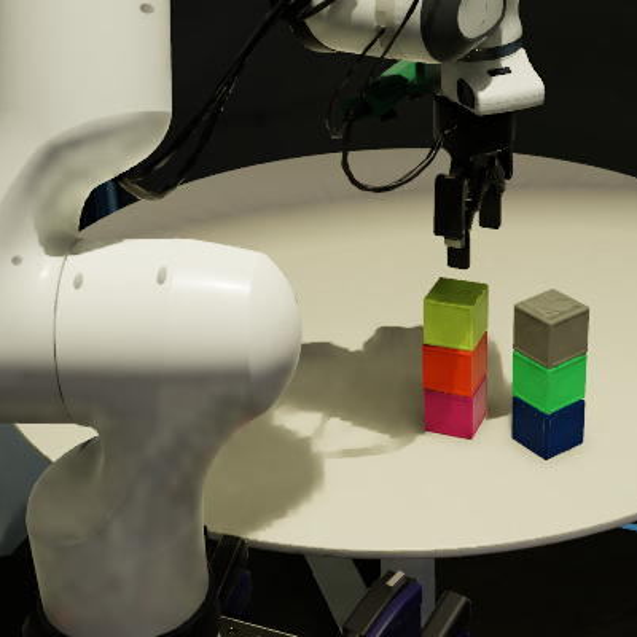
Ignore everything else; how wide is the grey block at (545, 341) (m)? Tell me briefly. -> I'd say 0.07m.
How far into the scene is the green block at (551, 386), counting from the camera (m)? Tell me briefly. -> Maybe 1.36m.
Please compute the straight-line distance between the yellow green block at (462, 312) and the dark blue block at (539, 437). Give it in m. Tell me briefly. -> About 0.15m, straight-line.
